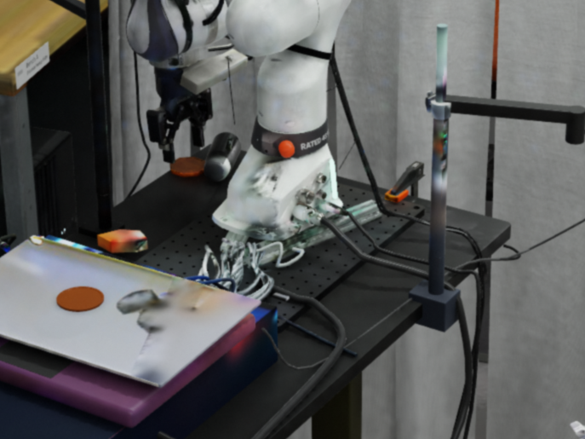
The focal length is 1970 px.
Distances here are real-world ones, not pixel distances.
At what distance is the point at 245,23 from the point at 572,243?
95.8 centimetres

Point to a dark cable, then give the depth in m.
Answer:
[461,321], 3.038 m

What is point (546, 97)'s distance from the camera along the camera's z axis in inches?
139.81

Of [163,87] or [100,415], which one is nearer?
[100,415]

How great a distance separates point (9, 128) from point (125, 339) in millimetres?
1496

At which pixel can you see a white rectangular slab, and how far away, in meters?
(146, 363), 2.613 meters

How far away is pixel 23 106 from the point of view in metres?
4.074

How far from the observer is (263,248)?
308.9 cm

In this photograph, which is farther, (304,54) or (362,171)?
(362,171)

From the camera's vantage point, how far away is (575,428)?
2700 millimetres

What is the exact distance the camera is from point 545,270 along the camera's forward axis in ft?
12.153

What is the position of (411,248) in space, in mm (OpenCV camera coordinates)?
(192, 47, 3180)

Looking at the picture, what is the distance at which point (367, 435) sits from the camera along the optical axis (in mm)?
4041

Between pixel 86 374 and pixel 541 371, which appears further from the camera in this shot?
pixel 541 371

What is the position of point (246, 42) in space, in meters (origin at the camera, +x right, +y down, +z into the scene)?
(-0.070, -0.268, 2.982)

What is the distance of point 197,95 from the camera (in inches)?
133.93

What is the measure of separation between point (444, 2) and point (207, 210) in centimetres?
59.5

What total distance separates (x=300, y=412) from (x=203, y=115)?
0.827 metres

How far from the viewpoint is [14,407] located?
2.614 meters
